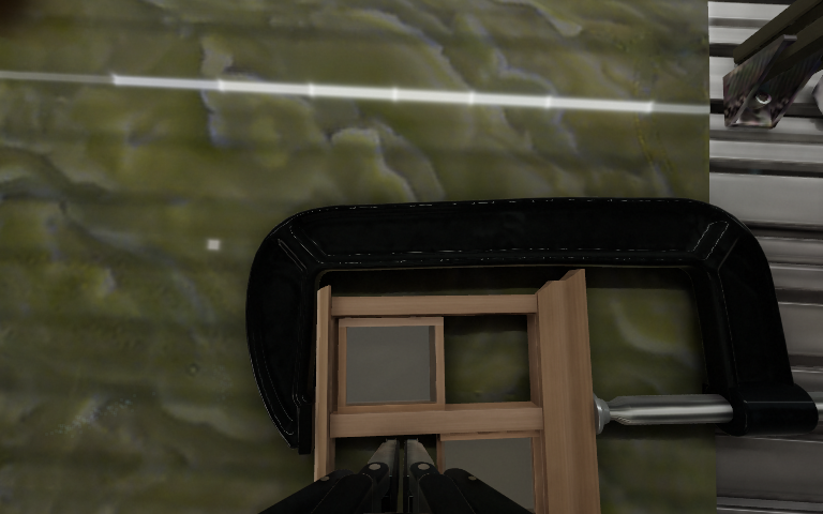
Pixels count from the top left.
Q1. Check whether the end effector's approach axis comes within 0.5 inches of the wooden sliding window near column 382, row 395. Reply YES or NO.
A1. NO.

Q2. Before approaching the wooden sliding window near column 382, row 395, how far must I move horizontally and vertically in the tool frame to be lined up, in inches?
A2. Left: 0.5 inches and up: 1.0 inches.

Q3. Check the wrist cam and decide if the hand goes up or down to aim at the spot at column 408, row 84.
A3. Up.

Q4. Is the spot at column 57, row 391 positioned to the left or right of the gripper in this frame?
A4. Left.

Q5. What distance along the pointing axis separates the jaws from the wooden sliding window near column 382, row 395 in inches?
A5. 0.6 inches.

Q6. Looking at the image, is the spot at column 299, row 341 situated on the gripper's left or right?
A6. Left.

